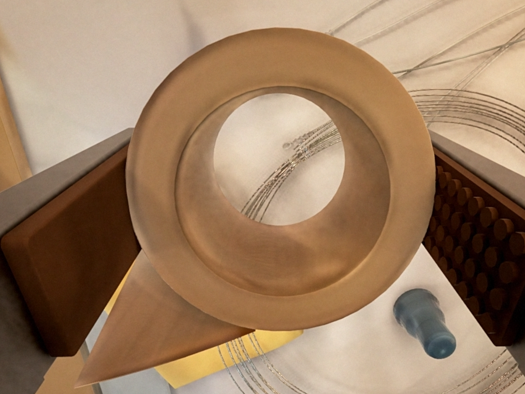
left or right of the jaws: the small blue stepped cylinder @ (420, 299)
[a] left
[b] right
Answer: [b]
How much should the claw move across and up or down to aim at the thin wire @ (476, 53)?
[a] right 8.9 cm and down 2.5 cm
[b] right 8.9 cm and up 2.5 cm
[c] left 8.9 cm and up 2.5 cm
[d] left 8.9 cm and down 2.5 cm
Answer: [b]
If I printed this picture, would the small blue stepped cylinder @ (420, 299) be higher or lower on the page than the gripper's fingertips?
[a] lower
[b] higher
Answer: [a]
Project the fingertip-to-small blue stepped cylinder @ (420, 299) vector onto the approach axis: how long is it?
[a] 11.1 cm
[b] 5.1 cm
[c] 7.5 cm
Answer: [b]
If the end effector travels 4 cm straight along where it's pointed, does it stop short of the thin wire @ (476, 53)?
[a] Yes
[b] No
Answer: [a]
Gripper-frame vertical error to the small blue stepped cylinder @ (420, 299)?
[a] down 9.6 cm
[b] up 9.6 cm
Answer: [a]
